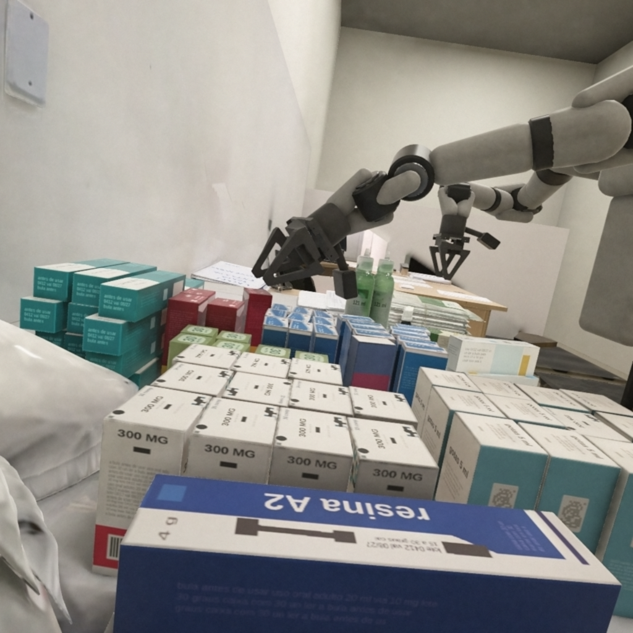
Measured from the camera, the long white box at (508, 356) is 674 mm away.
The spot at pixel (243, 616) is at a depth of 162 mm.
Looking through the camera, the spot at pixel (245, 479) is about 225 mm away.
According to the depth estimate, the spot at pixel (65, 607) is 181 mm from the camera.
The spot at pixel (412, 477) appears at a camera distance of 225 mm.
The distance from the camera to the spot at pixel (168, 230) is 1227 mm.
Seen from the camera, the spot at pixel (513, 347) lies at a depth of 673 mm.
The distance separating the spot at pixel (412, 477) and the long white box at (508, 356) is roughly 511 mm.
